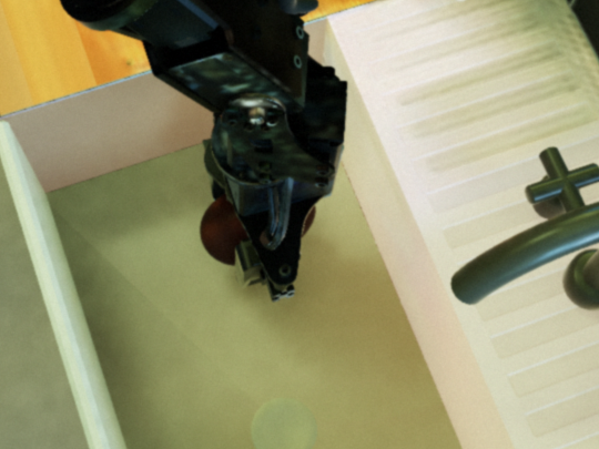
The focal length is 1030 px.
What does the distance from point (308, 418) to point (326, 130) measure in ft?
0.61

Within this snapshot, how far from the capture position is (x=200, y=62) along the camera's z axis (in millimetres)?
348

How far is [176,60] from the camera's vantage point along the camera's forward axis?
353 millimetres

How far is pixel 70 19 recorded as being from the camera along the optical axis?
1.653 feet

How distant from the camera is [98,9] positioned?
315 mm

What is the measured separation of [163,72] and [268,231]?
4.46 inches

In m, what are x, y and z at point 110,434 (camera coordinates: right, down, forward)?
(-0.084, 0.093, 0.459)

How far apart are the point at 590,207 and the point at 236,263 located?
0.664 feet

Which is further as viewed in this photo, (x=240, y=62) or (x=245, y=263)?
(x=245, y=263)

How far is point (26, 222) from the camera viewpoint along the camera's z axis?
1.530 ft

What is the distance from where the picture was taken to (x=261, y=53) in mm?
349

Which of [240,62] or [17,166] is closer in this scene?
[240,62]

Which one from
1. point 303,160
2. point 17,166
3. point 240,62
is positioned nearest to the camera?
point 240,62

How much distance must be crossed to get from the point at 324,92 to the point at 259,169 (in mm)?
40

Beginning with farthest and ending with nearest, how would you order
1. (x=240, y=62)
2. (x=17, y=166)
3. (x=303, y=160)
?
(x=17, y=166)
(x=303, y=160)
(x=240, y=62)

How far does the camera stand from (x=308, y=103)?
1.334ft

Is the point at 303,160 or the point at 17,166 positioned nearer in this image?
the point at 303,160

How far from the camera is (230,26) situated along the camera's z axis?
33.6 cm

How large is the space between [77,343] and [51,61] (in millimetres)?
139

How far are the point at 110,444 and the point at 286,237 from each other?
11.9 centimetres

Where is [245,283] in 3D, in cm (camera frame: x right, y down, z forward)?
(-2.6, 2.9, 50.4)

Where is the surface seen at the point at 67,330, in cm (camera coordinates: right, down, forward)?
(-10.1, 4.6, 44.9)

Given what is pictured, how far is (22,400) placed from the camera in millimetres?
975
